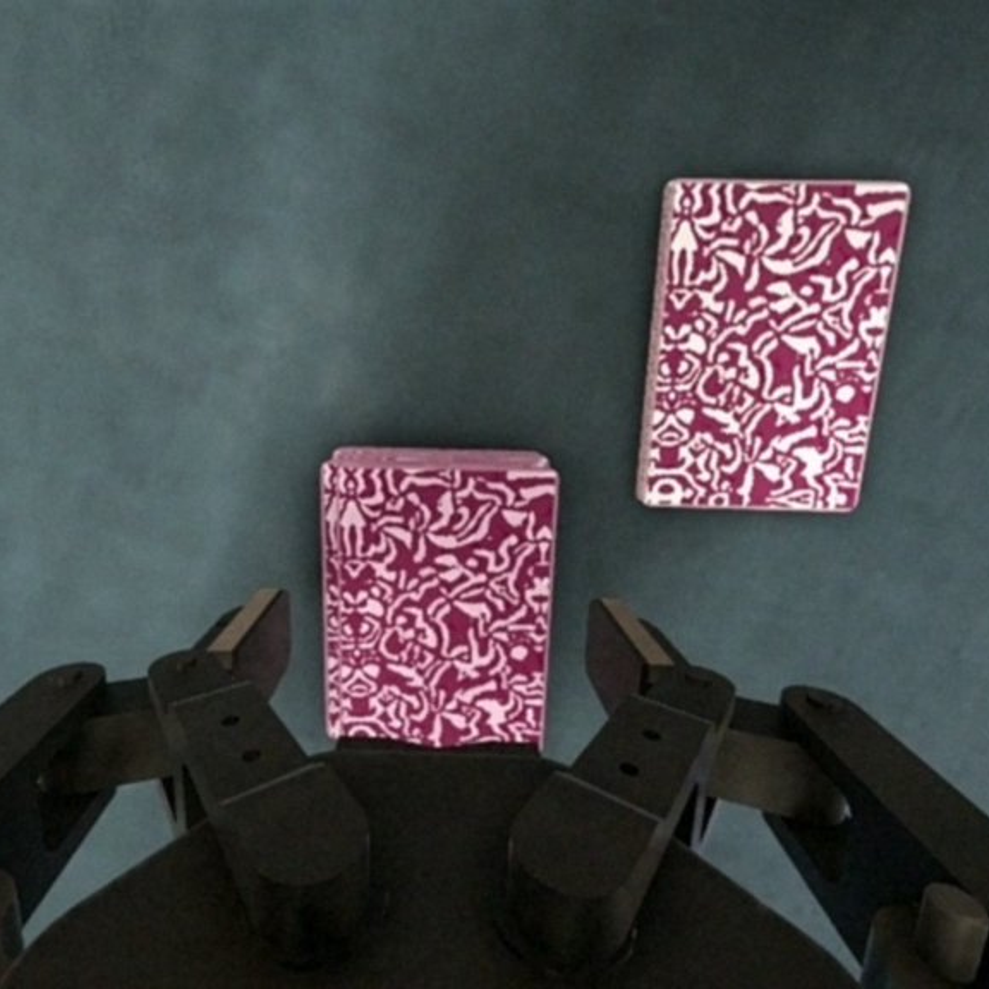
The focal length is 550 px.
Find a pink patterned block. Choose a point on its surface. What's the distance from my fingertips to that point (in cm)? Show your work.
Where the fingertips would meet: pixel (437, 622), depth ≈ 15.2 cm
Pink patterned block: pixel (771, 313), depth ≈ 15.3 cm
Forward = object depth - fingertip depth = 15.3 - 15.2 = 0.1 cm
Right of the fingertips ≈ 9.3 cm
Down from the fingertips ≈ -8.6 cm
Distance = sqrt(forward^2 + right^2 + down^2) = sqrt(0.1^2 + 9.3^2 + (-8.6)^2) = 12.7 cm
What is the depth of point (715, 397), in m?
0.16
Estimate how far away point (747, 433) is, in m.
0.16
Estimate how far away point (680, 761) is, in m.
0.07
